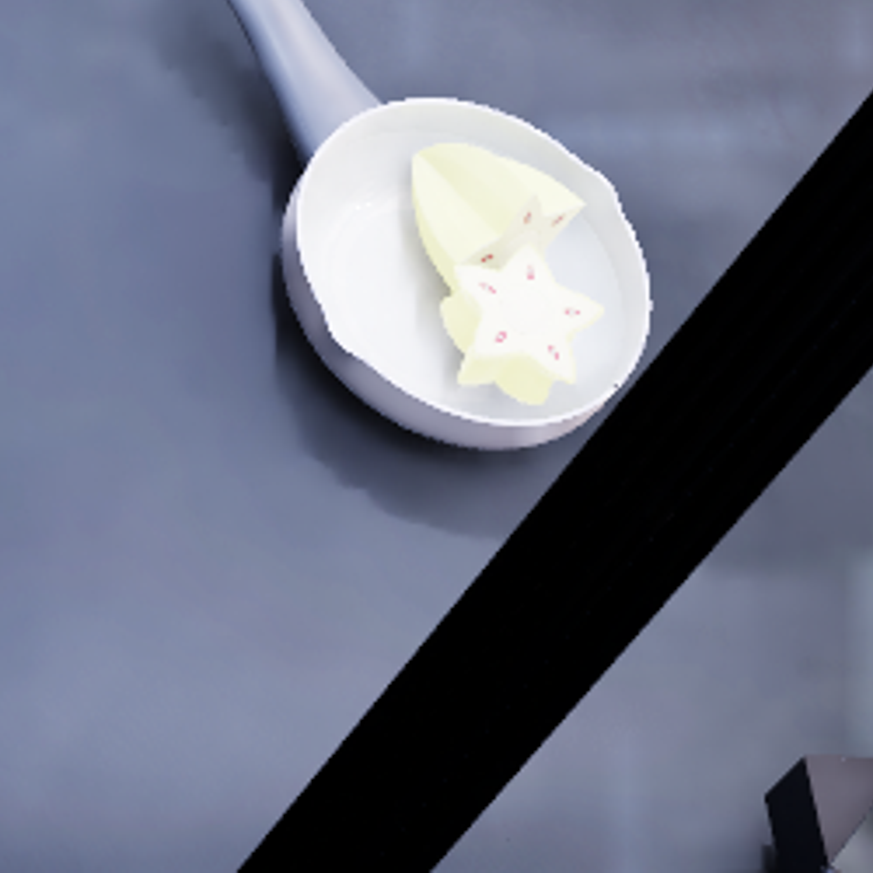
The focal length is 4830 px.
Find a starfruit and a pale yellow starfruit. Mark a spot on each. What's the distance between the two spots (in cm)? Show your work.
Starfruit: at (532, 347), depth ~ 145.2 cm
Pale yellow starfruit: at (515, 197), depth ~ 146.4 cm
Offset in the image plane ~ 4.5 cm
Depth offset = 146.4 - 145.2 = 1.2 cm
Distance = sqrt(offset in the image plane**2 + depth offset**2) = sqrt(4.5**2 + 1.2**2) = 4.7 cm
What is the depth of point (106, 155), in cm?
146.7
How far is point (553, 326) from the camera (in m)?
1.460
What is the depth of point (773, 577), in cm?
148.6
